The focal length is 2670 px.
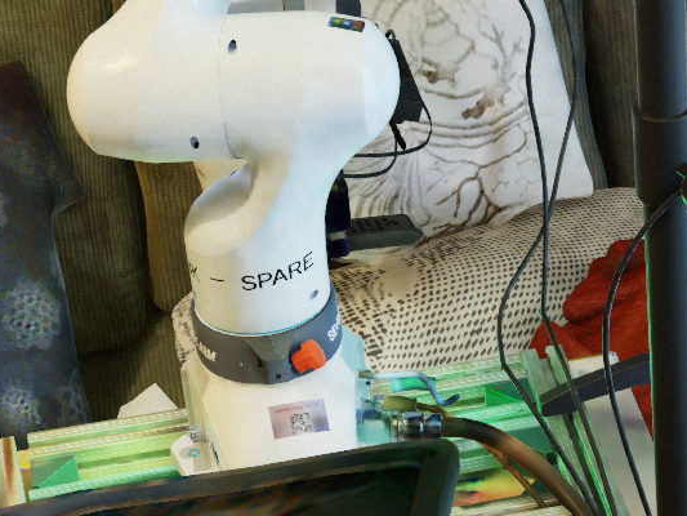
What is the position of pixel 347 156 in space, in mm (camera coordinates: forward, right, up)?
(2039, 3, 77)

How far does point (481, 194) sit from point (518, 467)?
0.706m

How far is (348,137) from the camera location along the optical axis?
6.604 feet

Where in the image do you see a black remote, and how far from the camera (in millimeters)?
(380, 225), 2721 millimeters

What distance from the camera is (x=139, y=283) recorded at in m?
3.015

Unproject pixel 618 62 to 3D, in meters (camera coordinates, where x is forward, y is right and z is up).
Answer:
(3.002, 0.308, 0.219)

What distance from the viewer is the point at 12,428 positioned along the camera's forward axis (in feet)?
9.099

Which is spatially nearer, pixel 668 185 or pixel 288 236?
pixel 668 185

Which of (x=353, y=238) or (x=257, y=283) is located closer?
(x=257, y=283)

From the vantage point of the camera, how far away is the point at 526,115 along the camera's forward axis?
286.8 cm

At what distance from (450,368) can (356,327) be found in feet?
1.403

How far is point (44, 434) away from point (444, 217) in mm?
724

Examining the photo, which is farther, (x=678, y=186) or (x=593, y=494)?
(x=593, y=494)

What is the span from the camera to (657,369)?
6.265 ft

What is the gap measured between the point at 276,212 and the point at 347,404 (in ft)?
0.593

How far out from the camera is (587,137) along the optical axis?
119.46 inches

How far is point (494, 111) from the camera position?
112.87 inches

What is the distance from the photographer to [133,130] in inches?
79.40
